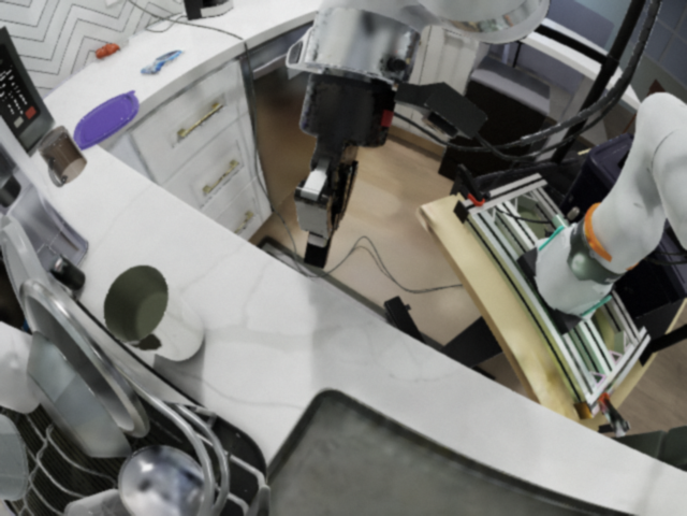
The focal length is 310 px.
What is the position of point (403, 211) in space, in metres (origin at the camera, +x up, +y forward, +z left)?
(0.242, 1.585, -0.309)

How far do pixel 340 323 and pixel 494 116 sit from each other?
1393 mm

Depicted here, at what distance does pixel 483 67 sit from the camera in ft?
4.013

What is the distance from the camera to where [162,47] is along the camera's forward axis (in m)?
0.700

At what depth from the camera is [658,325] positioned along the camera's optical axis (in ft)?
1.605

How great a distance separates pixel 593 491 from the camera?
0.681 ft

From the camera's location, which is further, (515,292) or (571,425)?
(515,292)

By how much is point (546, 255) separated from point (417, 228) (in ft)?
3.491

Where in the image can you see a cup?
[149,295]

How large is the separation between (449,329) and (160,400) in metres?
1.282

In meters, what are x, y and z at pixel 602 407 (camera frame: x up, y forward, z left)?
(-0.269, 0.377, -0.466)

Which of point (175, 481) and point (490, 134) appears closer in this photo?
point (175, 481)

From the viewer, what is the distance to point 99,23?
647mm

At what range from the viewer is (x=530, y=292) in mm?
503

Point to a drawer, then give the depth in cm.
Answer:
(177, 126), 68.7 cm

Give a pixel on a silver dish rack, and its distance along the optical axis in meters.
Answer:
(260, 509), 0.122 meters

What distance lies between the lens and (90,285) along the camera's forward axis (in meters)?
0.317

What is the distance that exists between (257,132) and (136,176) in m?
0.651

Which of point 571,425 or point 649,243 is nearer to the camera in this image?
point 571,425

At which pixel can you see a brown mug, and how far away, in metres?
(60, 160), 0.369 metres

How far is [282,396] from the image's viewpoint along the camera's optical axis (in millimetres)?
275
